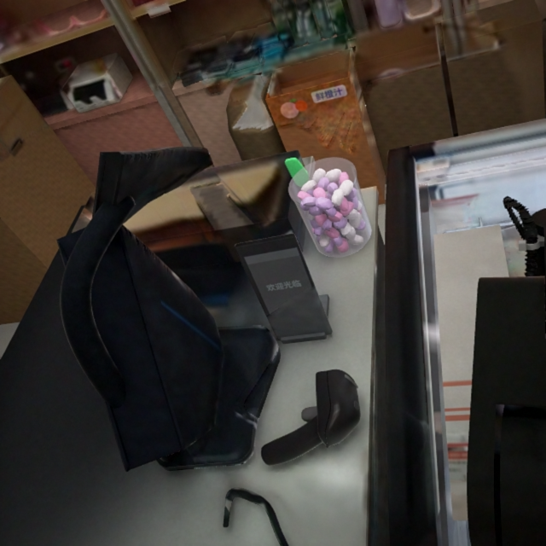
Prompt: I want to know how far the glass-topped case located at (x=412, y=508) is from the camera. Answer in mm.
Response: I'd estimate 629 mm.

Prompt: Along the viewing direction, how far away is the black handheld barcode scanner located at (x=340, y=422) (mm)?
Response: Close to 658 mm.

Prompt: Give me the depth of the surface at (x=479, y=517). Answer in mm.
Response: Somewhere near 223 mm.

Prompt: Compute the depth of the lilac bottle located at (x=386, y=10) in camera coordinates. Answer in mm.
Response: Estimated at 1965 mm.

